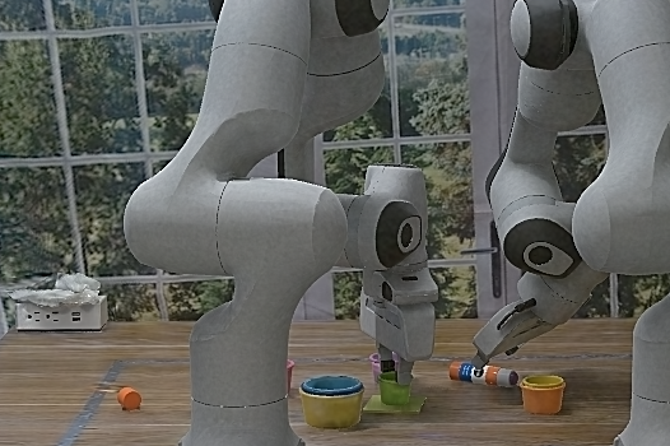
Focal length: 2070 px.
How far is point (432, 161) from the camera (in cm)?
330.8
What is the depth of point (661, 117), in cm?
225.9
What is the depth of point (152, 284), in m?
3.391
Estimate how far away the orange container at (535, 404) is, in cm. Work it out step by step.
Actual size ~ 5.1 cm
Opposite edges: (523, 398), (561, 399)
Apparent size = sqrt((561 - 523)**2 + (399 - 398)**2) = 38 px
Distance from the camera = focal length * actual size / apparent size = 2070 * 5.1 / 38 = 277.8 cm
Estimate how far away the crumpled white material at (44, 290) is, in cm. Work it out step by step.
Actual size ~ 13.8 cm
Opposite edges: (15, 290), (99, 290)
Apparent size = 99 - 15 = 84 px
Distance from the camera = focal length * actual size / apparent size = 2070 * 13.8 / 84 = 340.1 cm
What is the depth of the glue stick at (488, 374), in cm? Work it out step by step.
Actual size ~ 10.4 cm
Opposite edges: (449, 369), (518, 379)
Apparent size = sqrt((518 - 449)**2 + (379 - 369)**2) = 70 px
Distance from the camera = focal length * actual size / apparent size = 2070 * 10.4 / 70 = 307.5 cm
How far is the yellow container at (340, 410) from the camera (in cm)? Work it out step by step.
Actual size ~ 7.8 cm
Opposite edges: (303, 408), (361, 407)
Apparent size = sqrt((361 - 303)**2 + (408 - 407)**2) = 58 px
Distance from the camera = focal length * actual size / apparent size = 2070 * 7.8 / 58 = 278.4 cm
